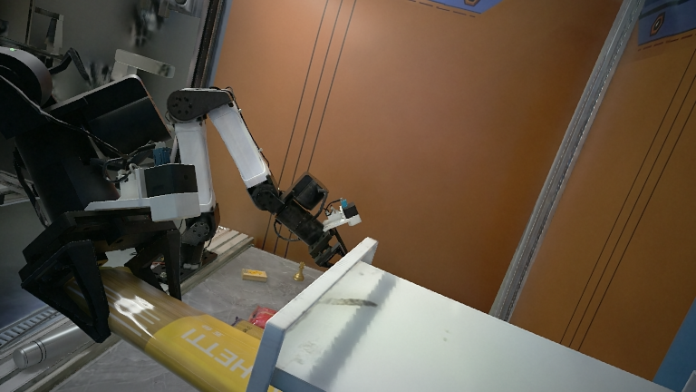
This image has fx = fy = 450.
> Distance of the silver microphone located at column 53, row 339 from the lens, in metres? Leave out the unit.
0.64
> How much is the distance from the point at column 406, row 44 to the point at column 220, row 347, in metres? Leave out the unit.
0.98
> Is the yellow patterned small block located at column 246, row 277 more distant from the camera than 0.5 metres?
yes
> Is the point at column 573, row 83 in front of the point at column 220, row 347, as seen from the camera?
no
